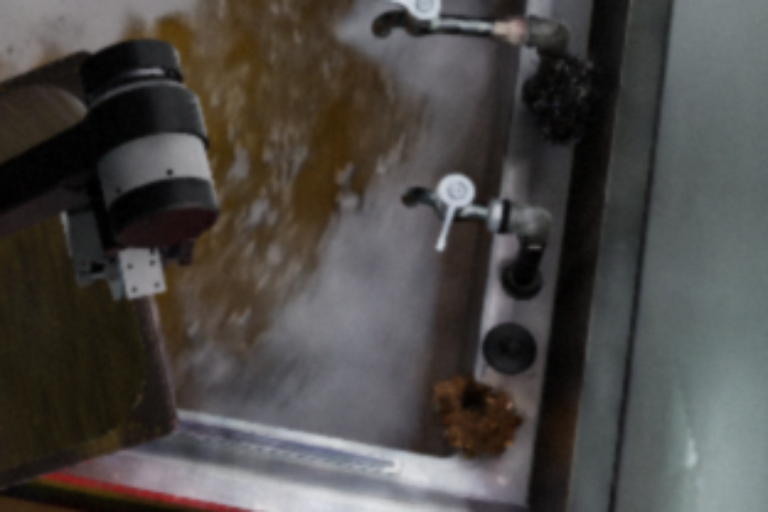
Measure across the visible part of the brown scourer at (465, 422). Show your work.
Physical span: about 6.3 cm
Edges: (445, 439), (501, 393)
Apparent span = sqrt((501 - 445)^2 + (439 - 393)^2) = 72 px
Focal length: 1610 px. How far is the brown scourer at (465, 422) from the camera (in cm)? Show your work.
Depth = focal length * physical span / apparent span = 1610 * 6.3 / 72 = 140.9 cm
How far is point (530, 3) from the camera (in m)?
1.500
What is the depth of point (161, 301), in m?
1.534
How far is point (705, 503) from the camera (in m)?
1.197
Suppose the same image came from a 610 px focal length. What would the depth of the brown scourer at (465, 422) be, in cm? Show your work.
Depth = focal length * physical span / apparent span = 610 * 6.3 / 72 = 53.4 cm
